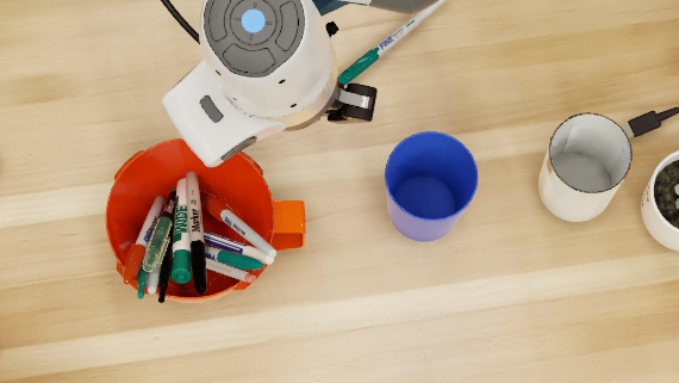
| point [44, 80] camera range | 7 feet. |
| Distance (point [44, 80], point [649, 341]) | 2 feet. |
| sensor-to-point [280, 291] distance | 6 feet. |
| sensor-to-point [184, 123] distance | 6 feet. |
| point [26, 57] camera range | 7 feet. |
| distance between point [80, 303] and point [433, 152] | 1 foot. |
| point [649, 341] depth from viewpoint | 6 feet. |
